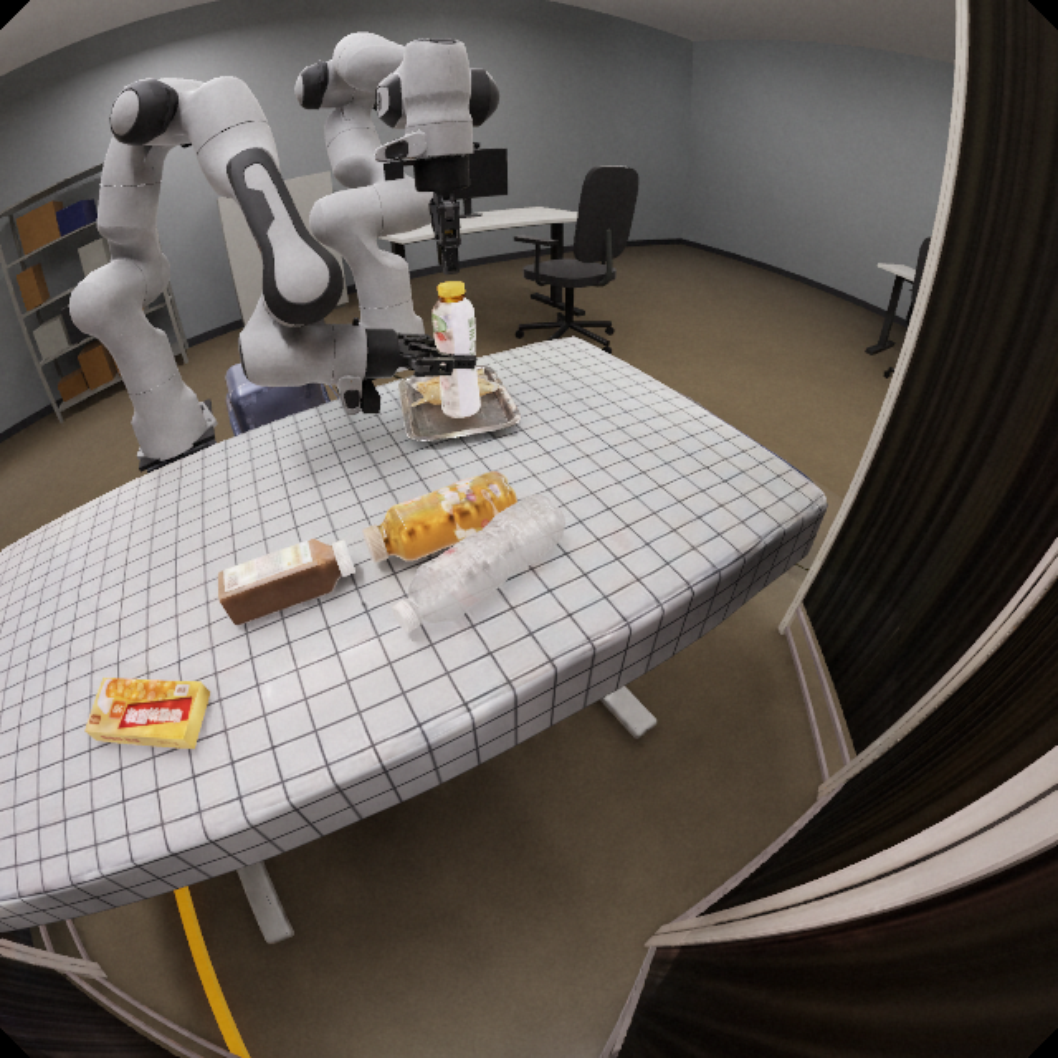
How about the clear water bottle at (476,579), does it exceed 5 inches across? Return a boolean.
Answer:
false
